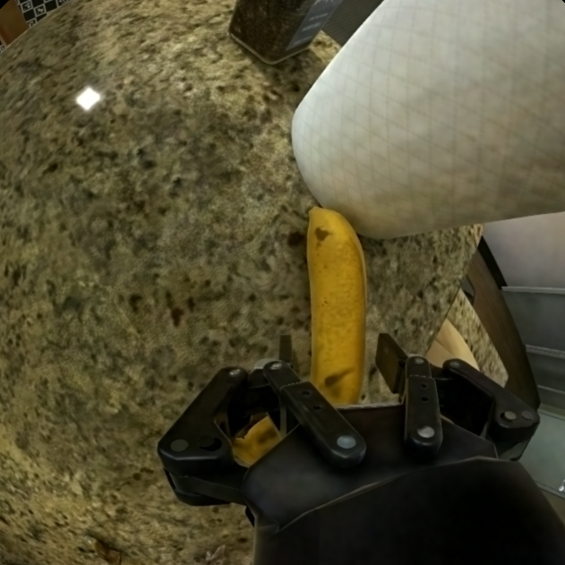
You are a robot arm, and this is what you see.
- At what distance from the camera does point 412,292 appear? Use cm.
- Around 21.9 centimetres.
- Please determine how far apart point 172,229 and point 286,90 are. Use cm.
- Best guess: 13.6 centimetres.
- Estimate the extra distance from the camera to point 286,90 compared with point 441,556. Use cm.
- By about 16.2 centimetres.
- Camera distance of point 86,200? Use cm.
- That's 13.9 centimetres.
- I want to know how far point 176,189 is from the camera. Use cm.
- Looks like 15.8 centimetres.
